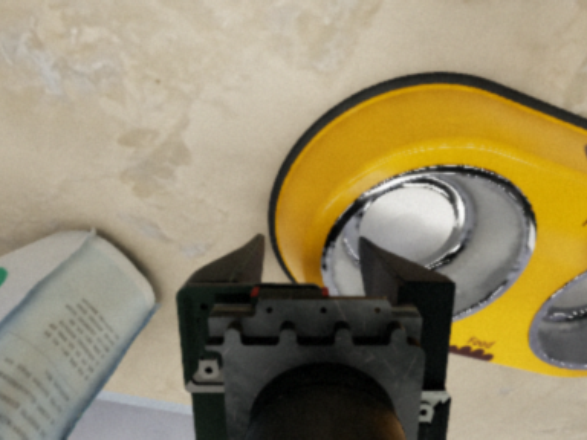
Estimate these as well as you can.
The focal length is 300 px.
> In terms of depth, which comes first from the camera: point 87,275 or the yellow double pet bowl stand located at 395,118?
the yellow double pet bowl stand located at 395,118
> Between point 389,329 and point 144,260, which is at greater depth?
point 144,260
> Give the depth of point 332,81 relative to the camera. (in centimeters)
18.0 centimetres
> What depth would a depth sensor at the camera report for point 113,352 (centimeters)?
21.8 centimetres
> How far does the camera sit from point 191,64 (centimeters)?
17.7 centimetres
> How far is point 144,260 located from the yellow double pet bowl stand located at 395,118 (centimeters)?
22.6 centimetres
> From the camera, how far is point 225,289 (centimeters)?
12.1 centimetres
